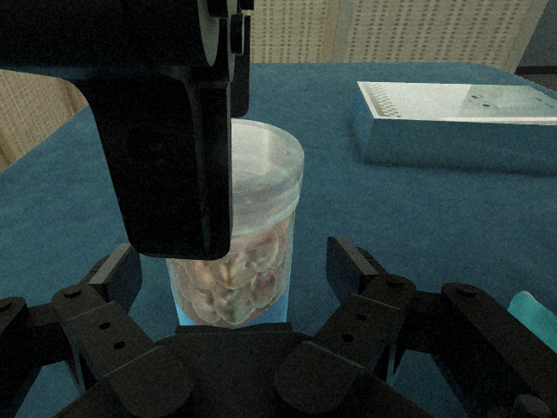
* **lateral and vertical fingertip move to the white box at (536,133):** right by 0.26 m / up by 0.05 m
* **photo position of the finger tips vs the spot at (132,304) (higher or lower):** higher
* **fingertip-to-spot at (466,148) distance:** 0.27 m
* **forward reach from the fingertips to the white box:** 0.14 m
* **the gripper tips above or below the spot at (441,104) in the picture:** below
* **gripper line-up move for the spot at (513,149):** right by 0.25 m / up by 0.03 m
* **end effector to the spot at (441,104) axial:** 0.19 m
